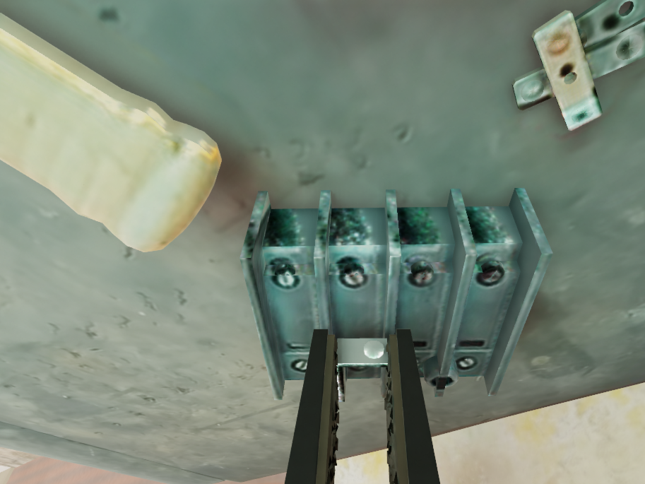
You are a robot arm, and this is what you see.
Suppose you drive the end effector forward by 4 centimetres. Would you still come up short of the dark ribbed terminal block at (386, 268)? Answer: Nope
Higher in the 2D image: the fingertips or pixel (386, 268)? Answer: Pixel (386, 268)
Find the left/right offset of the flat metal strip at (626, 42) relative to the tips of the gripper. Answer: Right 61 millimetres
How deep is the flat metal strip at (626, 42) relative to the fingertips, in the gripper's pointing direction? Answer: 30 millimetres
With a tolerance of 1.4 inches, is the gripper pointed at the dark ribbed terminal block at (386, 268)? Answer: Yep
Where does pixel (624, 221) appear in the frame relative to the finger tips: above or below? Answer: Above
